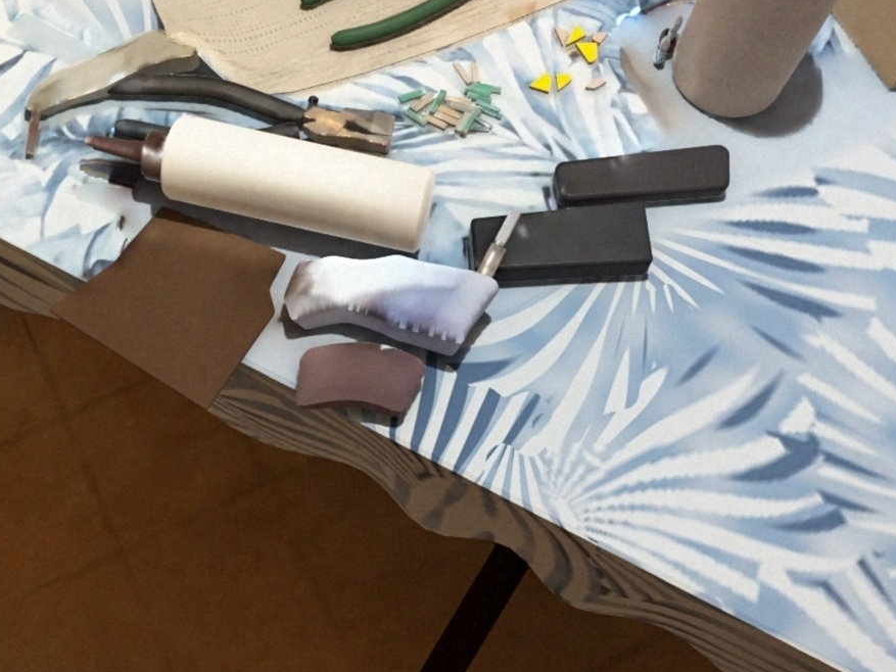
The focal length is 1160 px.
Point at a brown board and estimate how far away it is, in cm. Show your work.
Location: (222, 301)
Edges: (120, 253), (256, 339)
Apparent size = sqrt((256 - 120)^2 + (339 - 253)^2) = 161 px
True size ≈ 11.6 cm
Depth = focal length * true size / apparent size = 1160 * 11.6 / 161 = 83.6 cm
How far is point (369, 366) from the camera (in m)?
0.752
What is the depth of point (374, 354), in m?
0.755
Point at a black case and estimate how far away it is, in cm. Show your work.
Location: (557, 233)
Edges: (566, 208), (573, 278)
Apparent size = sqrt((573 - 566)^2 + (278 - 208)^2) = 70 px
True size ≈ 5.0 cm
Depth = focal length * true size / apparent size = 1160 * 5.0 / 70 = 82.9 cm
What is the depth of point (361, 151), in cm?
84.9
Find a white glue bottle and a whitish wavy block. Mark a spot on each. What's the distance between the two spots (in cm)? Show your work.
White glue bottle: at (316, 171), depth ≈ 77.6 cm
Whitish wavy block: at (382, 302), depth ≈ 76.4 cm
Offset across the image ≈ 9.9 cm
Depth offset = 77.6 - 76.4 = 1.2 cm
Distance = sqrt(offset across the image^2 + depth offset^2) = sqrt(9.9^2 + 1.2^2) = 10.0 cm
